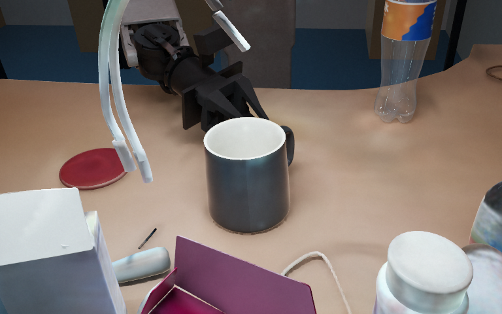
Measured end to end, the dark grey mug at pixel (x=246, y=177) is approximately 13.2 cm.
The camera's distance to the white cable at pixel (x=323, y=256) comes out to 45.5 cm.
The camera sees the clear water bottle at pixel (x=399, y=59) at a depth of 62.7 cm.
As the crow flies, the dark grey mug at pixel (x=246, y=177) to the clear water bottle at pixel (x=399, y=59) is 31.3 cm.
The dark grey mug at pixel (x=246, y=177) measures 9.0 cm across.
